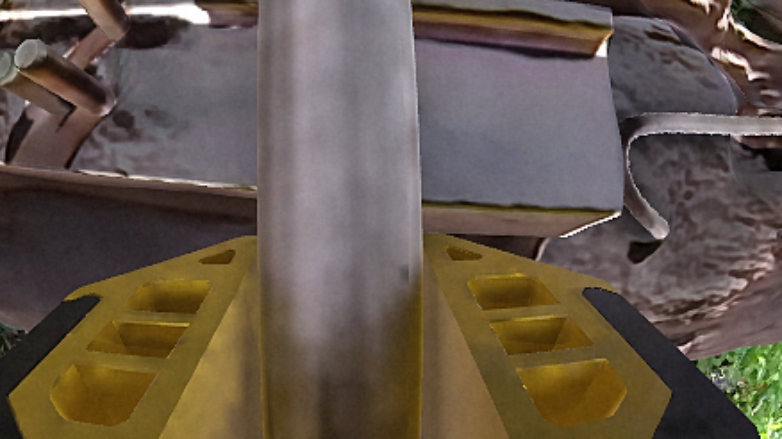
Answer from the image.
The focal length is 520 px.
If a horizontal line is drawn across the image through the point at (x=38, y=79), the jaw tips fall below it.
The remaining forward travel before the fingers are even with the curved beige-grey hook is 0.08 m.
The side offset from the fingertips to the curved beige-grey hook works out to 0.15 m right.
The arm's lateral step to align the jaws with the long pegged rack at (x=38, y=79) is 0.07 m left.
